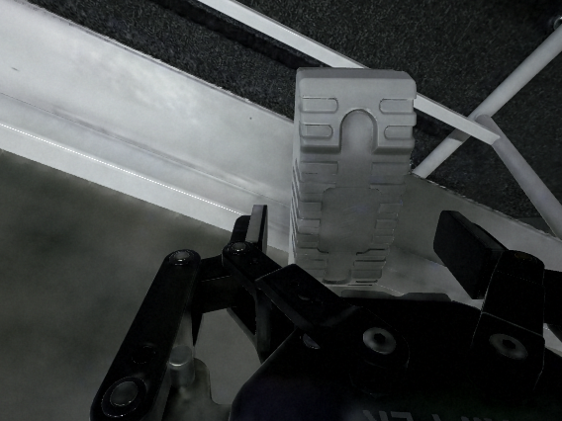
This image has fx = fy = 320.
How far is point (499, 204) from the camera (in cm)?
105.9
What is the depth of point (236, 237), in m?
0.129
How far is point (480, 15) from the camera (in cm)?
71.8
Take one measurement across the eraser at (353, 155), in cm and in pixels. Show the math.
Real size: about 12.5 cm
Opposite edges: (348, 286), (357, 68)
Apparent size = sqrt((357 - 348)^2 + (286 - 68)^2) = 218 px
